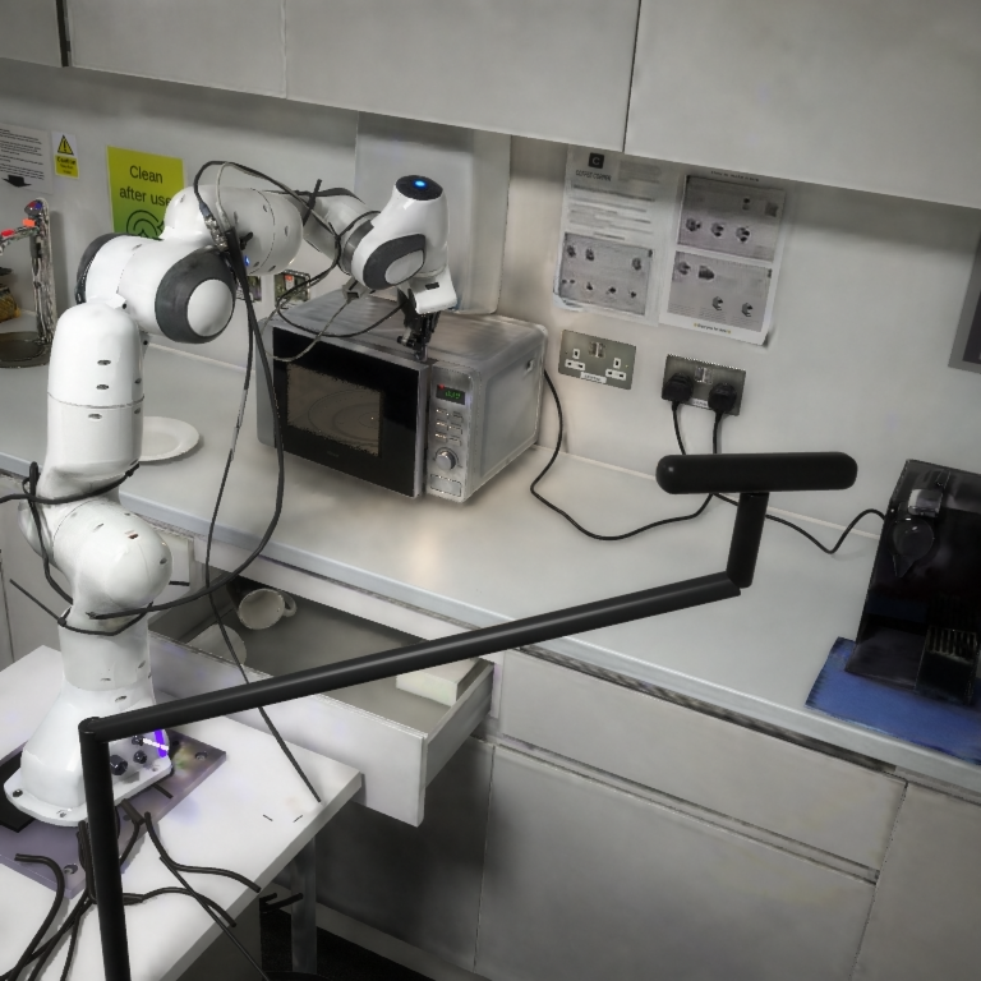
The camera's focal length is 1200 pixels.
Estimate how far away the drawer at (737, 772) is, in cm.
171.8
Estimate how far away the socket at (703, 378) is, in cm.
219.1
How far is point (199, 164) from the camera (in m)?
2.434
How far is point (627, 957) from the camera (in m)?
1.958
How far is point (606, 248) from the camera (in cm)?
211.5
